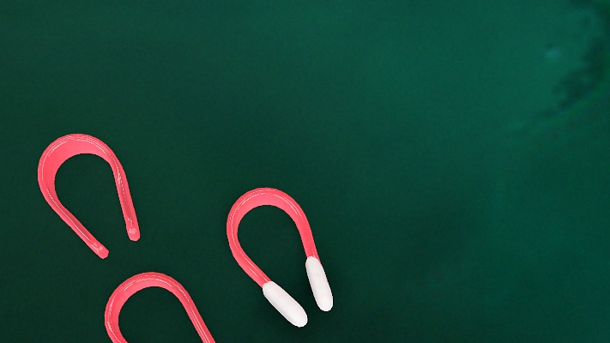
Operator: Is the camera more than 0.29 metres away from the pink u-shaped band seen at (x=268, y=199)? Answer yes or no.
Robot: no
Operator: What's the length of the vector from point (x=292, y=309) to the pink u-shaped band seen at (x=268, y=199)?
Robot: 0.032 metres
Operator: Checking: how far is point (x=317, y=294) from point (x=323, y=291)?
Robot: 0.002 metres
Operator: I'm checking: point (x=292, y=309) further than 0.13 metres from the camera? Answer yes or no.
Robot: yes
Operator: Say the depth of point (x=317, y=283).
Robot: 0.202 metres
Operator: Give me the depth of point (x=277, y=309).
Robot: 0.205 metres
